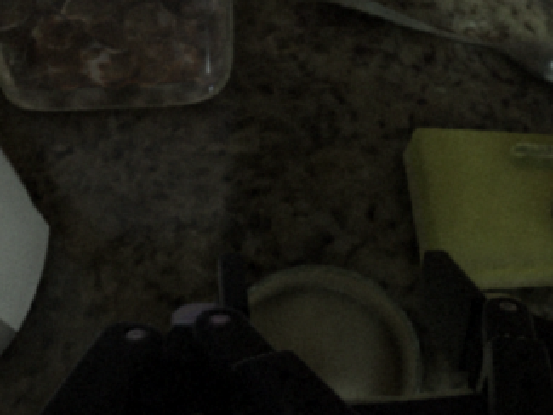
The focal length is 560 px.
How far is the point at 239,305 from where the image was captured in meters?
0.130

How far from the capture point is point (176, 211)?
9.12 inches

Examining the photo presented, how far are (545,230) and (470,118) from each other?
78 mm

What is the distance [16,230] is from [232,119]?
0.372ft

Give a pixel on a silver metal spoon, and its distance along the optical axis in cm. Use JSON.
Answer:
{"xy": [548, 56], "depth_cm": 27.9}

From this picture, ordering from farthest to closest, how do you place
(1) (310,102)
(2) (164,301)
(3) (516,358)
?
(1) (310,102) > (2) (164,301) > (3) (516,358)

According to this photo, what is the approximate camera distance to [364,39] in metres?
0.290

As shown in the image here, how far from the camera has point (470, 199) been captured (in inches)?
8.69

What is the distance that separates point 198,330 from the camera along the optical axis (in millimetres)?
115

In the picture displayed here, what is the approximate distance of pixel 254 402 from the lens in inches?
3.58

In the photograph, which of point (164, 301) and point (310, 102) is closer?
point (164, 301)

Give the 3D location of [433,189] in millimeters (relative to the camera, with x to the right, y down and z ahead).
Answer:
(64, -7, 222)

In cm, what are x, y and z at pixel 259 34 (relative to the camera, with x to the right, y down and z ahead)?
(-0.8, -9.2, 28.6)

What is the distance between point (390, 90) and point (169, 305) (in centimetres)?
15.2

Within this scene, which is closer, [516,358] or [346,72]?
[516,358]

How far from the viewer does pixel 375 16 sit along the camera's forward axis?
293mm

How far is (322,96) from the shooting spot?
10.56 inches

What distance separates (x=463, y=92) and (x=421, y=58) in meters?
0.030
